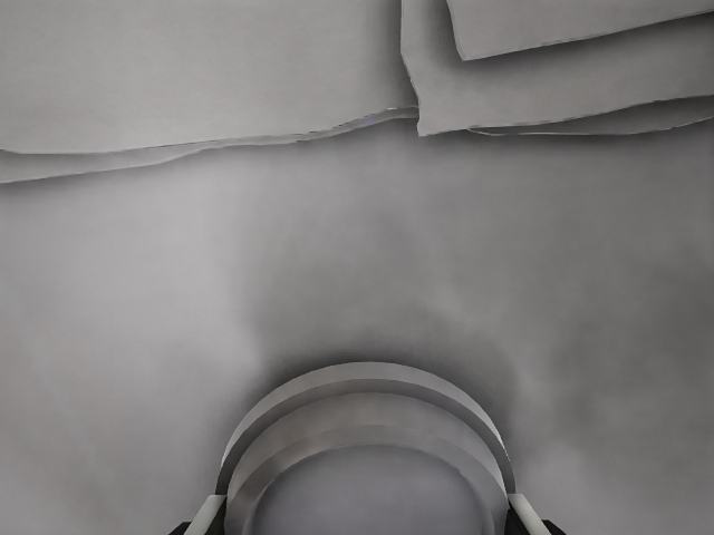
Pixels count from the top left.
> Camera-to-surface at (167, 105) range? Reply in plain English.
The surface at (167, 105) is at a depth of 3 inches.
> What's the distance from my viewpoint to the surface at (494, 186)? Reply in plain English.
From the lens, the surface at (494, 186) is about 4 inches away.
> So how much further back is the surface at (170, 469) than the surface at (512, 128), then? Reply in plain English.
The camera's distance to the surface at (170, 469) is greater than its distance to the surface at (512, 128) by 1 inch.
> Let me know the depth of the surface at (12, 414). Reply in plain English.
The surface at (12, 414) has a depth from the camera of 5 inches.
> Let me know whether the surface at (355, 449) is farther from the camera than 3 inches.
Yes.
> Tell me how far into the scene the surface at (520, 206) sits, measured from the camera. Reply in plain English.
The surface at (520, 206) lies at roughly 4 inches from the camera.
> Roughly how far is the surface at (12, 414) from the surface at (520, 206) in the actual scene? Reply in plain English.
As the crow flies, the surface at (12, 414) to the surface at (520, 206) is 7 inches.
